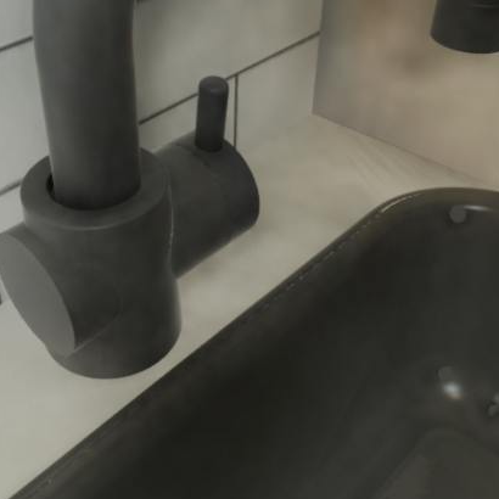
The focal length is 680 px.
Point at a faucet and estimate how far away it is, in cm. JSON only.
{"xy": [74, 302], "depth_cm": 14.6}
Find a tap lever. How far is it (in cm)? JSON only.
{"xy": [242, 186], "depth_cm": 17.5}
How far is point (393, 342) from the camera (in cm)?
21.9
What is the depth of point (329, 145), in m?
0.25
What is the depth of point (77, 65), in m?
0.13
